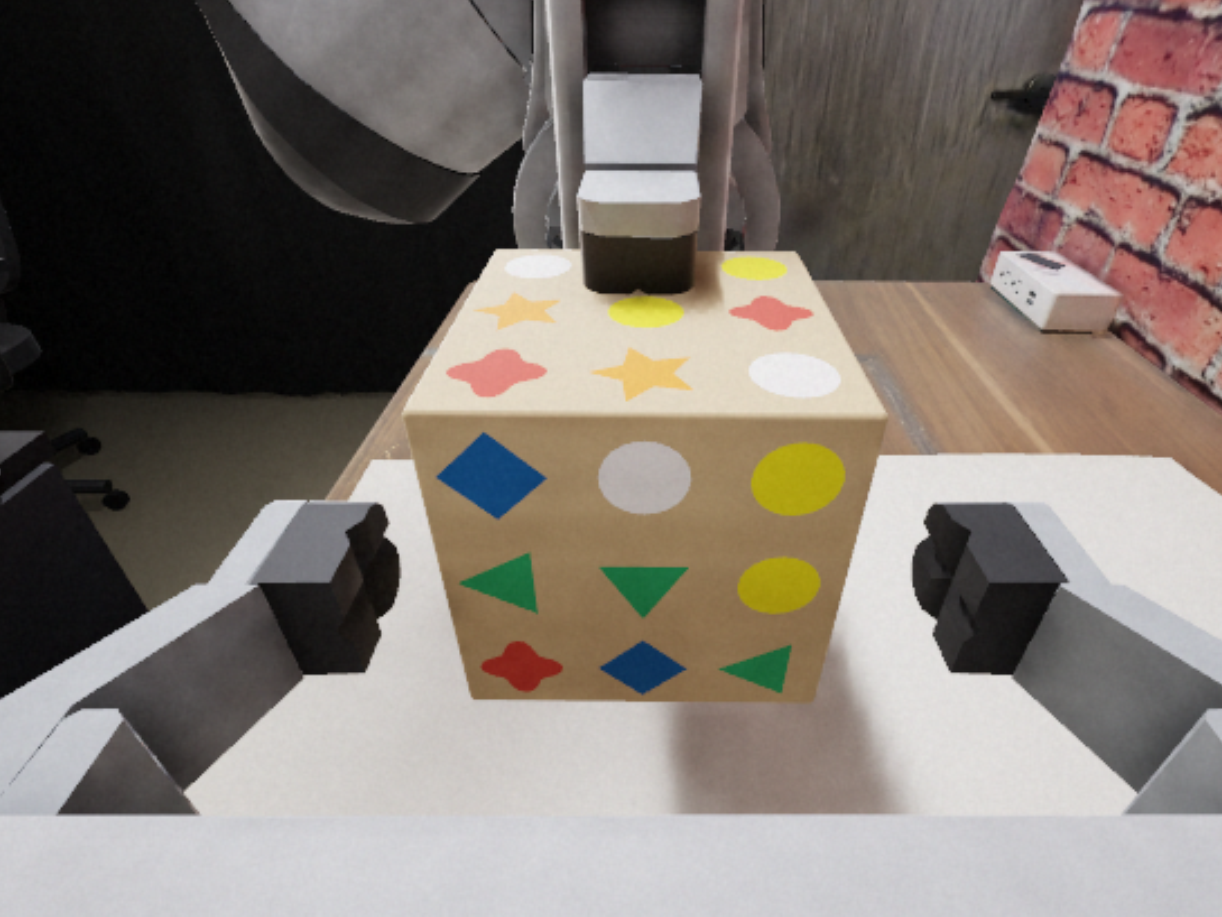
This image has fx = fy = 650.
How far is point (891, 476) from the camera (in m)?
0.478
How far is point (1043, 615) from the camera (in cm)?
8.0
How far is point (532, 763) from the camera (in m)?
0.301
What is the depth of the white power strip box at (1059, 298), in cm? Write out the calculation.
Real size: about 15.2 cm
Opposite edges: (998, 260), (1107, 329)
Size in the image = sqrt((1107 - 998)^2 + (329 - 260)^2) = 129 px
Distance from the camera = focal length * real size / size in the image = 650 * 15.2 / 129 = 76.6 cm
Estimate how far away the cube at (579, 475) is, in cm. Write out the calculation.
Real size: about 5.3 cm
Opposite edges: (417, 474), (872, 478)
Size in the image = sqrt((872 - 417)^2 + (478 - 474)^2) = 455 px
Distance from the camera = focal length * real size / size in the image = 650 * 5.3 / 455 = 7.6 cm
